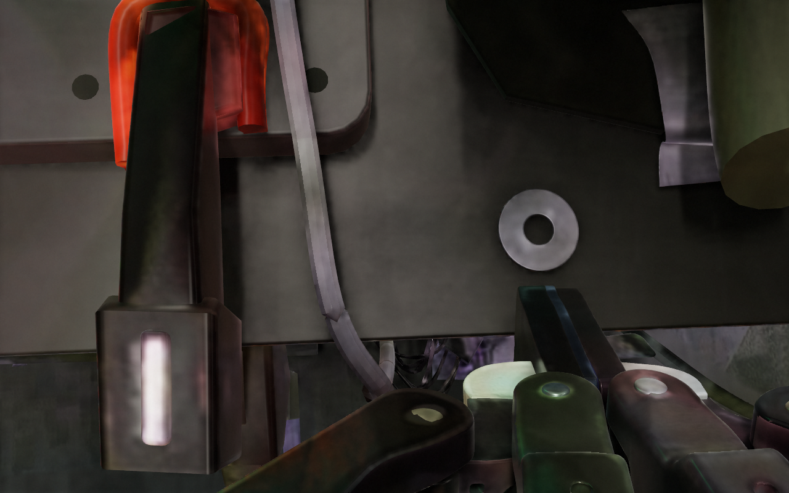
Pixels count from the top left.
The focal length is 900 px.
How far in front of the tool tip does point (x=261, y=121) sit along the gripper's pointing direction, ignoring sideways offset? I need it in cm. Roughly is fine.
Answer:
4 cm
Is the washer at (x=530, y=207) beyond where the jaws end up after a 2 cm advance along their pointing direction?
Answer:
Yes
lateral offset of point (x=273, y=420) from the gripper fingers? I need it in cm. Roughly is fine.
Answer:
Left: 6 cm
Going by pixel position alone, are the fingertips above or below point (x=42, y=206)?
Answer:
Below
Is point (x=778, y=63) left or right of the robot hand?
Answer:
Right
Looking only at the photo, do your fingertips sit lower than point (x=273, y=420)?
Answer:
No
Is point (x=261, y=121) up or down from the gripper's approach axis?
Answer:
Up
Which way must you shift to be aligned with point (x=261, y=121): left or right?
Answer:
Left
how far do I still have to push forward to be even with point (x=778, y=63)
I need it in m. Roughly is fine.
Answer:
0.02 m
